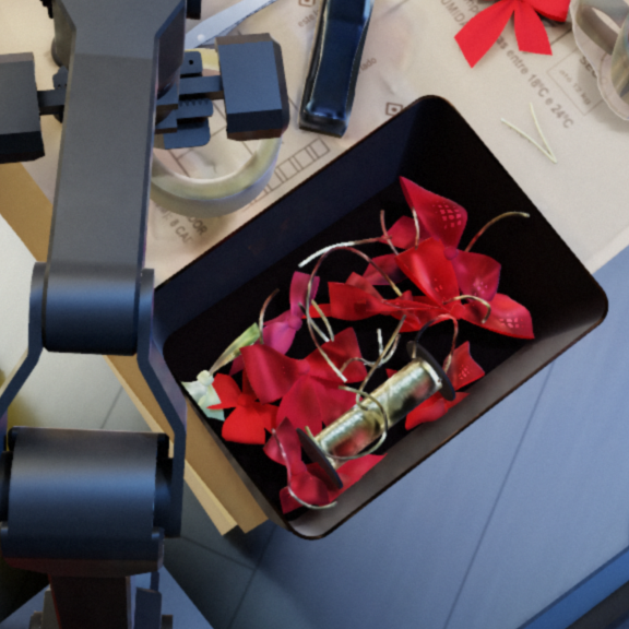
measured depth of the clear tape roll at [234, 198]:
89.5 cm
the gold cord spool at [398, 399] z-depth:
94.5 cm
depth reading for the spot at pixel [529, 308]:
100.0 cm
camera depth of the spot at pixel [407, 122]:
94.5 cm
the spot at pixel [546, 49] depth (from camera):
106.2 cm
direct distance the spot at pixel [248, 363]–the spot at pixel [182, 69]:
21.2 cm
the black stapler at [351, 7] depth from viewpoint:
99.7 cm
